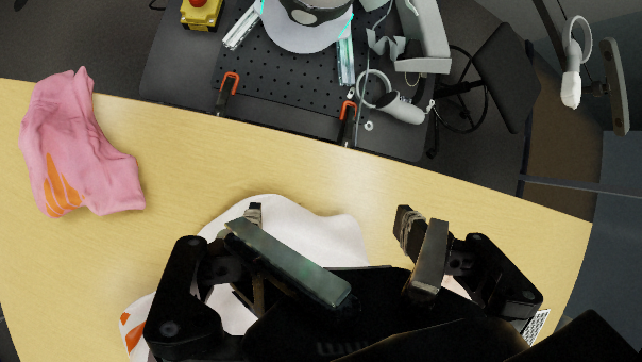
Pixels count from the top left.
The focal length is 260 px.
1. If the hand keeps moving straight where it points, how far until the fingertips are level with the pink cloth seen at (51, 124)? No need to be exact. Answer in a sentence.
I'd say 10cm.
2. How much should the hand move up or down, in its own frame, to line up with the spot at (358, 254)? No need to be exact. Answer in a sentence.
The up/down offset of the spot at (358, 254) from the tool axis, in the end effector's frame, is 12cm down.
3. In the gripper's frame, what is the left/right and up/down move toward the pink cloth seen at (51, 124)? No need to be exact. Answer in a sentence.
The in-plane displacement from the gripper axis to the pink cloth seen at (51, 124) amounts to 34cm left and 7cm up.
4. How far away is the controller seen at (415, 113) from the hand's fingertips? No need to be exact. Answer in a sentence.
The fingertips are 39cm from the controller seen at (415, 113).
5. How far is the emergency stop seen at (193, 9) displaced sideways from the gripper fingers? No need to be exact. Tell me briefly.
Probably 19cm left.
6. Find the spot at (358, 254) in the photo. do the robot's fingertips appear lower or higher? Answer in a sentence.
The robot's fingertips are higher in the photo.
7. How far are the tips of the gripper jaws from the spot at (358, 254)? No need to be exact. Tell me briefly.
Something like 17cm.
